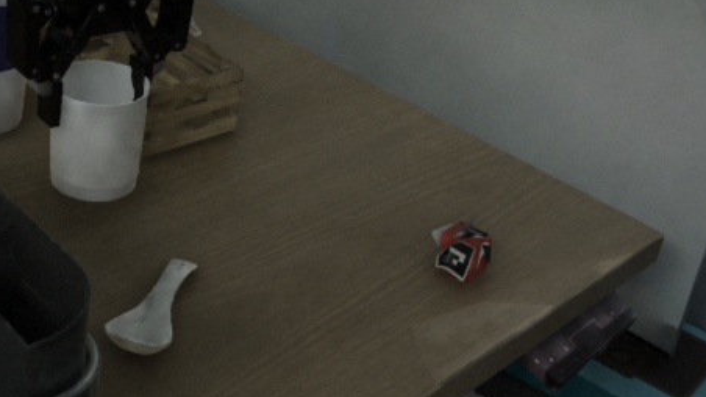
[request] what is distance of the white spoon @ (139,325) to the camera
A rough figure will do. Use a full sentence.
[reply] In camera coordinates, the white spoon @ (139,325) has a depth of 95 centimeters.
[request] Need depth of the white cup @ (83,136) from the camera. A rough figure will do. Use a full sentence.
[reply] The photo places the white cup @ (83,136) at a depth of 100 centimeters.
[request] Point (103,149) — depth? A rough figure will do. Use a full sentence.
[reply] From where the picture was taken, point (103,149) is about 101 centimeters away.
